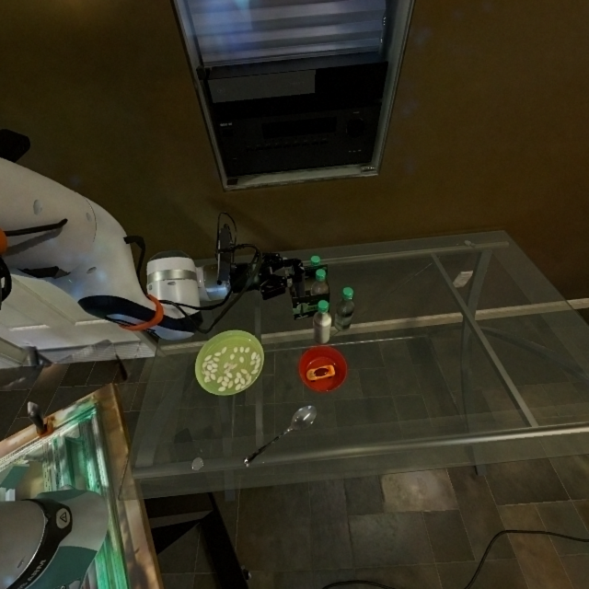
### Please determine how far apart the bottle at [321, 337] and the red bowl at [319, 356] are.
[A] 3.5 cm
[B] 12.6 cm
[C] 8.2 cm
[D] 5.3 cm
D

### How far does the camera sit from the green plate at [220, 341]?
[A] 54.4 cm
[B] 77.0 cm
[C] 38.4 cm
B

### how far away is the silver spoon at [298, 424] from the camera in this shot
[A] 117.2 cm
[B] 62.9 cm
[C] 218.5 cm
B

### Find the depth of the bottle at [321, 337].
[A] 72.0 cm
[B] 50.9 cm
A

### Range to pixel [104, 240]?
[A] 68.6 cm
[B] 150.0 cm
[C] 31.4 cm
C

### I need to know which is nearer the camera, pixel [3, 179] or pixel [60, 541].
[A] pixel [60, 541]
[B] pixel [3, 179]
B

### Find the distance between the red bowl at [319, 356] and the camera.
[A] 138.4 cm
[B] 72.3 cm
B

